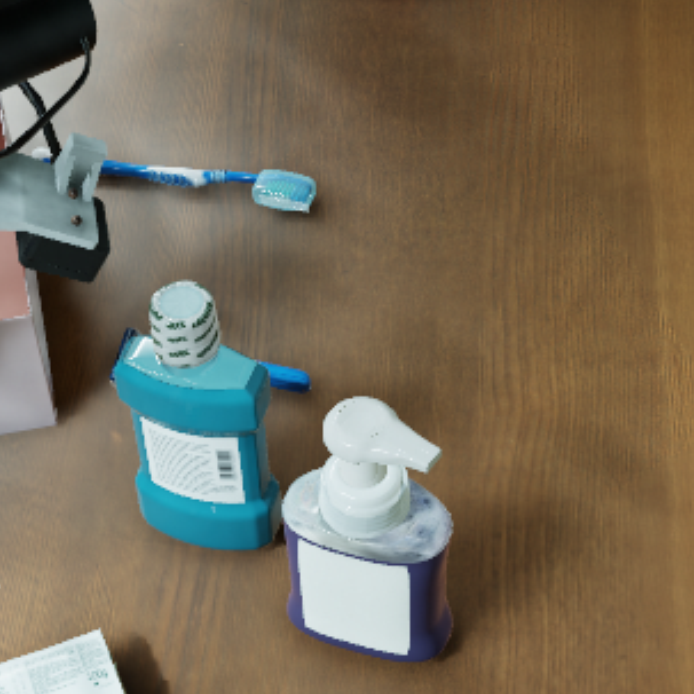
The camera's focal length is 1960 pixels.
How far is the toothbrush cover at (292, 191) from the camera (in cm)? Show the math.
Actual span ≈ 3.8 cm
Endpoints: (254, 184), (313, 196)
Apparent span = √((313 − 254)² + (196 − 184)²) = 60 px
Distance = focal length × actual span ÷ apparent span = 1960 × 3.8 ÷ 60 = 124.1 cm
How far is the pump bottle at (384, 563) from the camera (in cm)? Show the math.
Actual span ≈ 8.2 cm
Endpoints: (288, 566), (446, 562)
Apparent span = √((446 − 288)² + (566 − 562)²) = 158 px
Distance = focal length × actual span ÷ apparent span = 1960 × 8.2 ÷ 158 = 101.7 cm
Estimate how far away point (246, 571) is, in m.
1.05
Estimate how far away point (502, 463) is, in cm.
108.6
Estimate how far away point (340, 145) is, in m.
1.25
